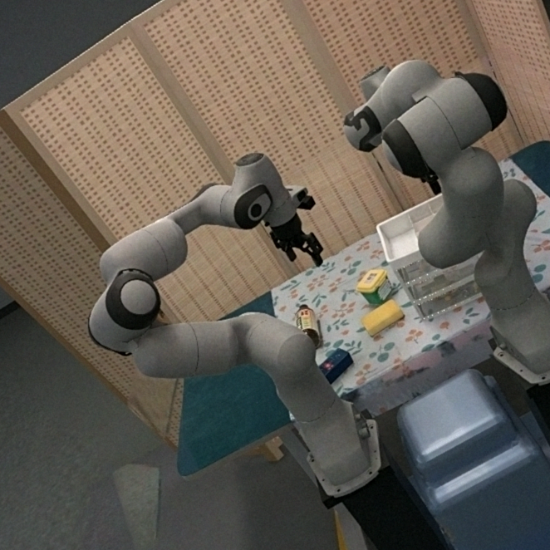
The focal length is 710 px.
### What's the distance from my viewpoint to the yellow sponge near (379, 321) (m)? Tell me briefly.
Approximately 1.95 m.

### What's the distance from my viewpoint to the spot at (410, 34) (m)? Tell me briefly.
Approximately 2.35 m.

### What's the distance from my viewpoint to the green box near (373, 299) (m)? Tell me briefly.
Approximately 2.06 m.

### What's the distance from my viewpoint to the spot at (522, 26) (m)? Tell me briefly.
Approximately 2.05 m.

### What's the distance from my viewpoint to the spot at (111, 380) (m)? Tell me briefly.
Approximately 2.86 m.

